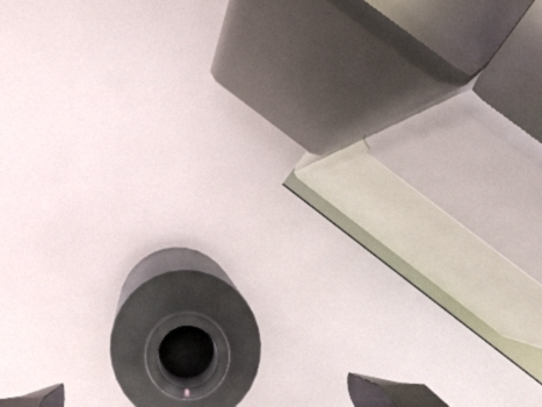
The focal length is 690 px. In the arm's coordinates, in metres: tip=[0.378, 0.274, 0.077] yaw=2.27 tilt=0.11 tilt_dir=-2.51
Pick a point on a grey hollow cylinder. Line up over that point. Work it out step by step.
Grey hollow cylinder: at (180, 300)
Spot straight below the gripper: (201, 369)
Offset right in the picture ~ -0.007 m
Offset up in the picture ~ 0.024 m
Picture right, in the arm's axes = (cos(yaw), sin(yaw)) = (cos(2.27), sin(2.27)) = (-0.644, 0.765)
Picture up, in the arm's axes = (-sin(yaw), cos(yaw)) = (-0.765, -0.644)
Move = offset right * picture right + offset up * picture up = -0.007 * (-0.644, 0.765) + 0.024 * (-0.765, -0.644) = (-0.014, -0.021) m
New position = tip + move = (0.378, 0.274) + (-0.014, -0.021) = (0.364, 0.253) m
Length of the move = sqrt((-0.014)**2 + (-0.021)**2) = 0.025 m
Lined up before the move (within 0.02 m)? 0.025 >= 0.02, so no
